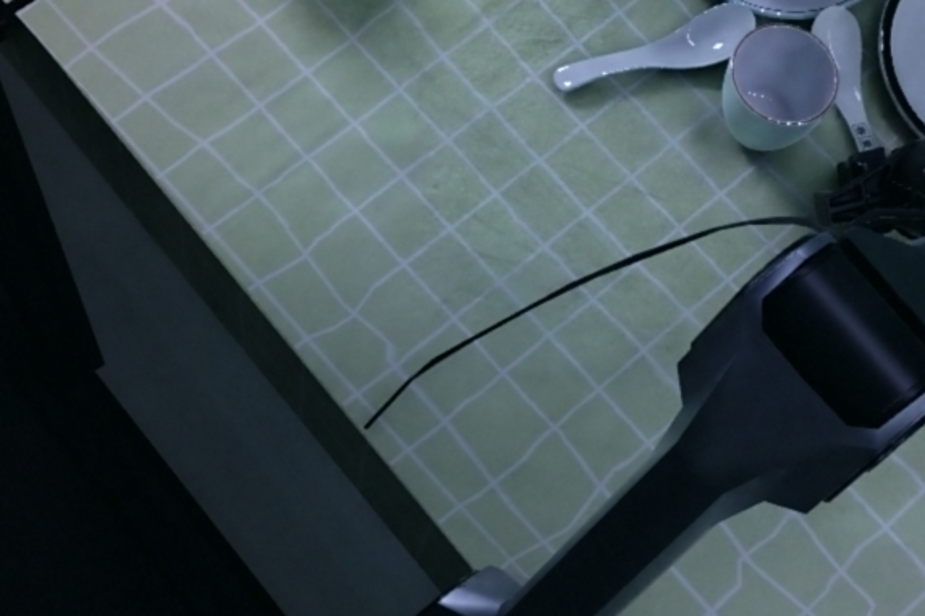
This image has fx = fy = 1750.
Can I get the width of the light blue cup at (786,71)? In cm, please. 7.5
